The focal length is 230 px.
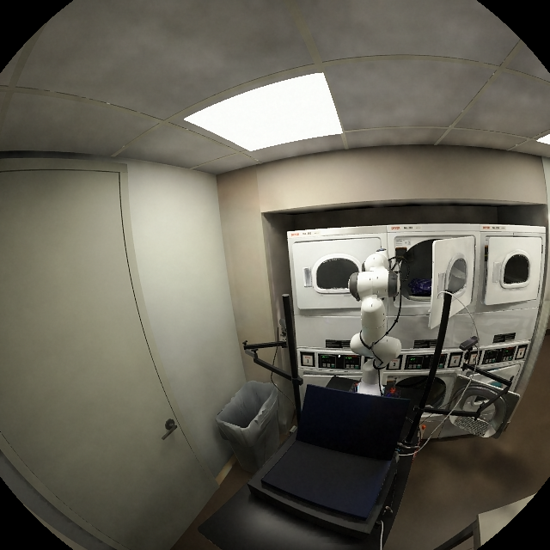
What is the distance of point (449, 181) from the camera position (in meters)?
1.131

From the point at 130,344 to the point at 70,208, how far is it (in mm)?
698

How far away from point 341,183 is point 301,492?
63.52 inches

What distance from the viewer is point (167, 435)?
102.6 cm

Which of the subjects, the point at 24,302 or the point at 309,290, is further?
the point at 309,290

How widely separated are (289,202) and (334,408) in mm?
1281

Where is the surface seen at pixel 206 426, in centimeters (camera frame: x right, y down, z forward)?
(-51.1, 113.5, 145.4)

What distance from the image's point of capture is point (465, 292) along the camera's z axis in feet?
3.795

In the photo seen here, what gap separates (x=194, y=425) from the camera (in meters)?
1.339

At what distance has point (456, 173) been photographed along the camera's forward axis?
109.4 cm

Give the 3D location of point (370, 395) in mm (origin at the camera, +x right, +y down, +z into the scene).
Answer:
(340, 428, 710)

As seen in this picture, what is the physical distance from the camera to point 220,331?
1736mm

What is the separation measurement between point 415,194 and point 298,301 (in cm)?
107.1

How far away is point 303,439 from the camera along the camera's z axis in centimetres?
78.3

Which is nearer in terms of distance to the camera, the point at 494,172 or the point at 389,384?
the point at 494,172

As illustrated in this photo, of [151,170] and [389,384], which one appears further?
[389,384]

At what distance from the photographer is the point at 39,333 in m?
0.548
